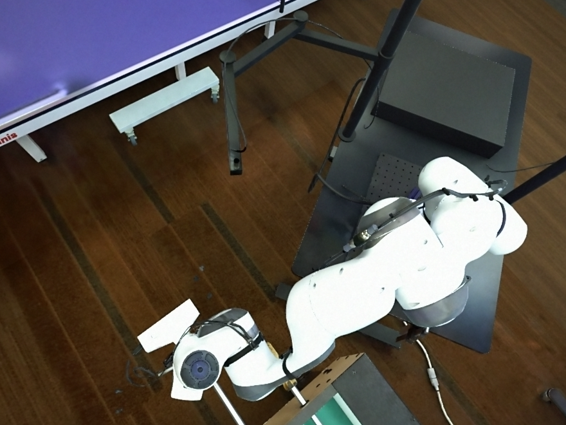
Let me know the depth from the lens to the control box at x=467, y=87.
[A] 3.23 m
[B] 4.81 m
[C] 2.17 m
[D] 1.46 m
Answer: D
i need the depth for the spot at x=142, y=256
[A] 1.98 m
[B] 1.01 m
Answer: A
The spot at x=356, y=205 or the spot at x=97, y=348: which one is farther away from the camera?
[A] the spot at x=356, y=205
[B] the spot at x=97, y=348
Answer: B
